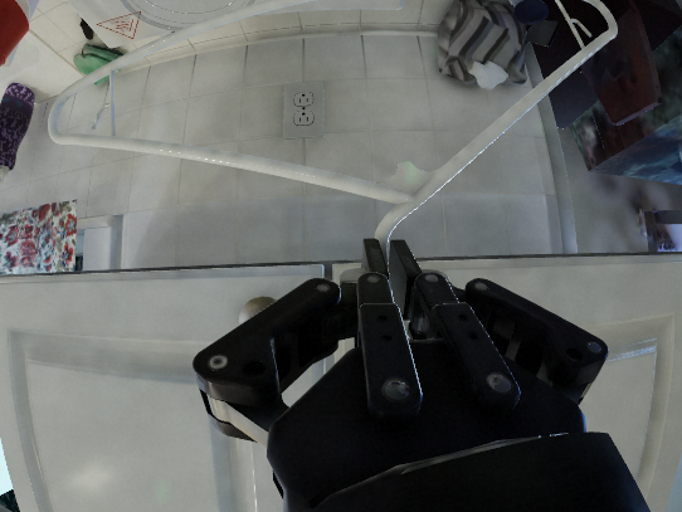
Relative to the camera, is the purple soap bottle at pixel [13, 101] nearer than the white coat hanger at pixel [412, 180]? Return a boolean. False
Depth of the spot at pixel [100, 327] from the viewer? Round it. Approximately 9 inches
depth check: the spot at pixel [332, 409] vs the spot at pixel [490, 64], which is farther The spot at pixel [490, 64]
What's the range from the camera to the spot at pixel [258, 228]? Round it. Approximately 22 inches
